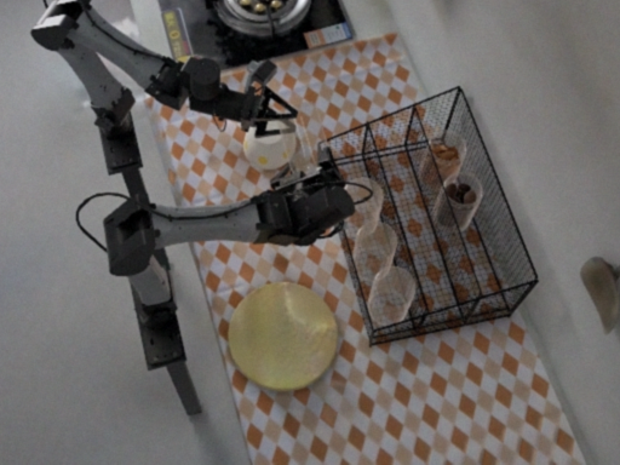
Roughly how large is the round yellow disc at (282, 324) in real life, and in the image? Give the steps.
Physical size ≈ 22.2 cm
Endpoints: (282, 282), (282, 391)
Size in the image = 391 − 282 = 109 px
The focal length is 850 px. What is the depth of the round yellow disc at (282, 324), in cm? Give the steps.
Depth = focal length × physical size / size in the image = 850 × 22.2 / 109 = 173.1 cm
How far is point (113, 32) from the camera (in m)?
1.611
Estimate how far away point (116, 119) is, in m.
1.836
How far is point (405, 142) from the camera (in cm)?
188.5
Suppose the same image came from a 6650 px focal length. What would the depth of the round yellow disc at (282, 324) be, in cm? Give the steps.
Depth = focal length × physical size / size in the image = 6650 × 22.2 / 109 = 1354.4 cm
